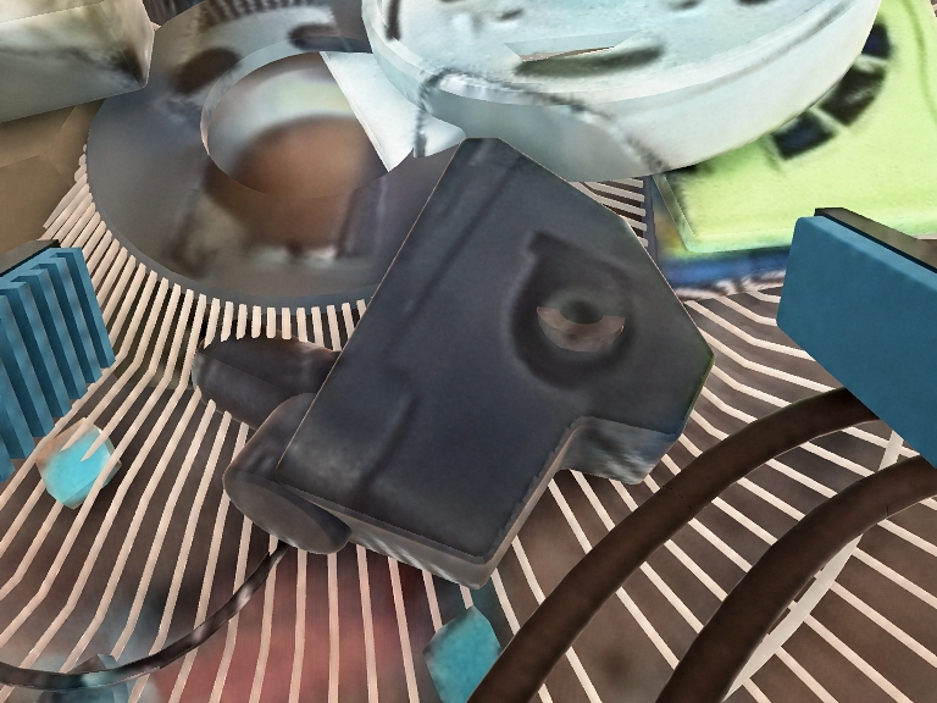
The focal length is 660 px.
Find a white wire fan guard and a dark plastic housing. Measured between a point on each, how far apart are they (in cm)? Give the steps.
White wire fan guard: pixel (150, 150), depth ≈ 13.0 cm
Dark plastic housing: pixel (453, 348), depth ≈ 10.4 cm
Gap in the image plane ≈ 7.2 cm
Depth gap = 13.0 - 10.4 = 2.6 cm
Total distance = √(gap in the image plane² + depth gap²) = √(7.2² + 2.6²) = 7.7 cm
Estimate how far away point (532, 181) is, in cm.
12.0
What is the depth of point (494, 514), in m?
0.092
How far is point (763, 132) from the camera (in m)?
0.125
